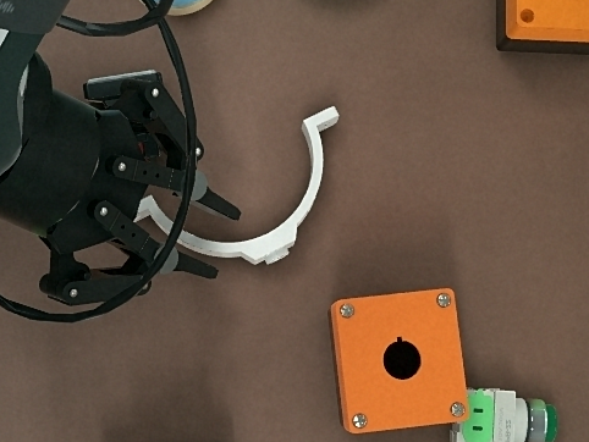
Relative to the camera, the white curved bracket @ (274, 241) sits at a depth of seventy-nine centimetres.
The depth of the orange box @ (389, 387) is seventy-four centimetres.
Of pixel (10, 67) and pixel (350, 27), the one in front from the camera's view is pixel (10, 67).
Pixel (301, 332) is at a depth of eighty-one centimetres.
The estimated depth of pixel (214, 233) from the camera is eighty-one centimetres.
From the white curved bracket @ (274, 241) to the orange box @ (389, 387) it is twelve centimetres.
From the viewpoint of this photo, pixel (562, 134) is eighty-three centimetres away.
